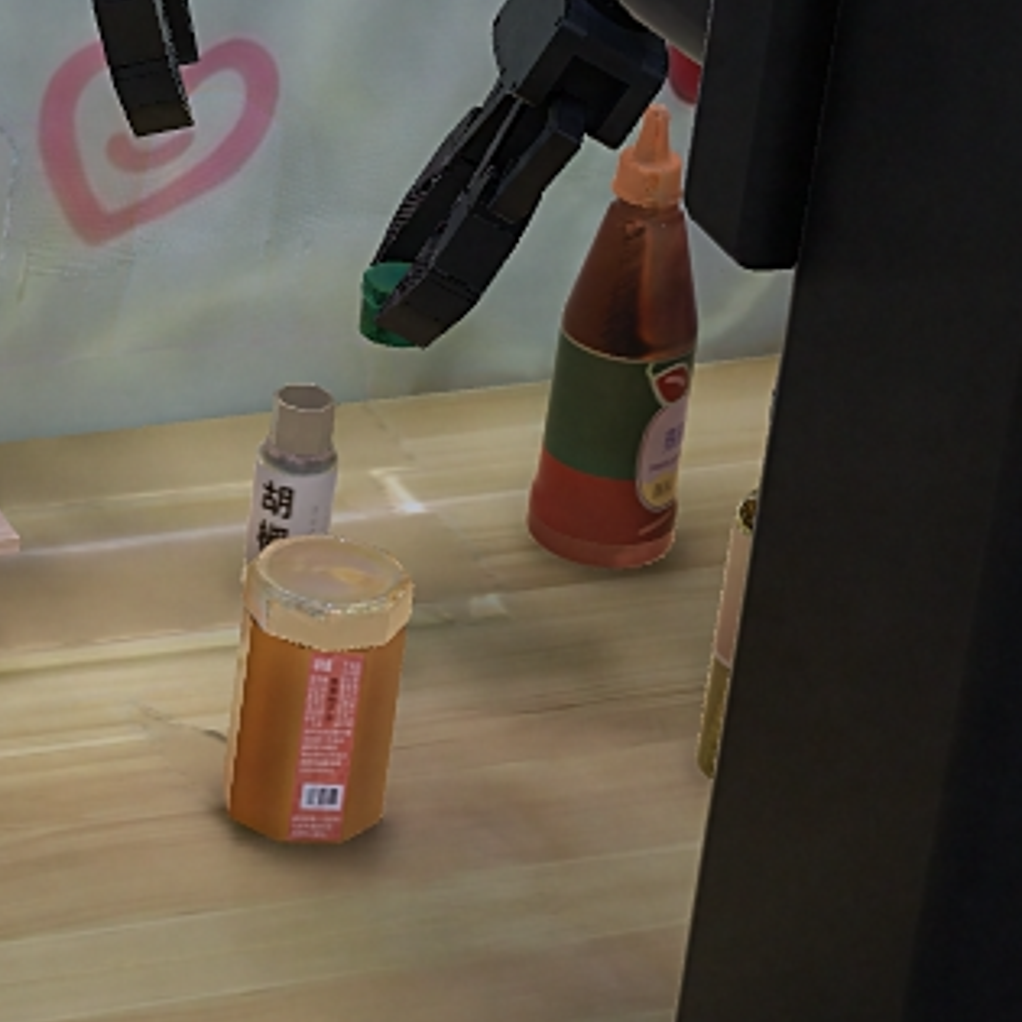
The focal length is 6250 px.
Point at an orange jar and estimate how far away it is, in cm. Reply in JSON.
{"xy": [306, 770], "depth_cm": 261.8}
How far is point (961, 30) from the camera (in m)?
2.149
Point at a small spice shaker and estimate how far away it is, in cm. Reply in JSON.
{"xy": [306, 488], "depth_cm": 278.5}
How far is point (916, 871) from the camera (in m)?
2.243
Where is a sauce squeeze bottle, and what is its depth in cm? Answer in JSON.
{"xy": [598, 465], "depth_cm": 285.1}
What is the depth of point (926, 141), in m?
2.180
